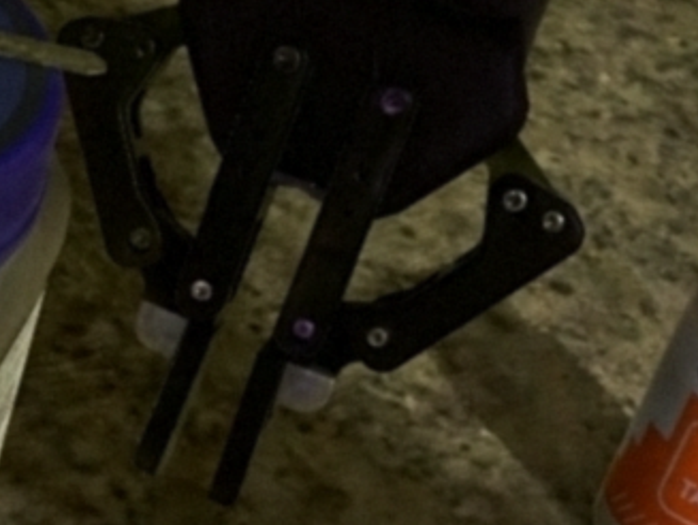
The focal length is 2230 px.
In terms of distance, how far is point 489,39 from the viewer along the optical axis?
0.504m

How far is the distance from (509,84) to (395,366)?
6.9cm

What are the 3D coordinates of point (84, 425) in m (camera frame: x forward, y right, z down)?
(0.603, -0.072, 0.044)

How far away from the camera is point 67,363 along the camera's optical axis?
0.623m

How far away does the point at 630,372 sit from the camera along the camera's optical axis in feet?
2.313

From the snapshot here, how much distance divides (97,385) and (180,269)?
0.111 meters

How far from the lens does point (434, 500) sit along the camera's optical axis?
0.623 meters

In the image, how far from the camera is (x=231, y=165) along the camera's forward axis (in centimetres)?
50.4

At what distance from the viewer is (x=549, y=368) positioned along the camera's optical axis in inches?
27.30

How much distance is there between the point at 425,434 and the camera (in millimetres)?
647

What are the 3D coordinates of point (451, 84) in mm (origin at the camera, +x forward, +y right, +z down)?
(506, 23, -40)

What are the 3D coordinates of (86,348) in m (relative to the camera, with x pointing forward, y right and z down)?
(0.631, -0.075, 0.025)

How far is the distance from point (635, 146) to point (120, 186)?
1.175 feet

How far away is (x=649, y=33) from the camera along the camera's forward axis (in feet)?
3.004

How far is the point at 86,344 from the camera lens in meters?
0.633

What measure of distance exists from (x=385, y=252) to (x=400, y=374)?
6.4 cm

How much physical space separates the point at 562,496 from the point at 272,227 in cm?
13.5
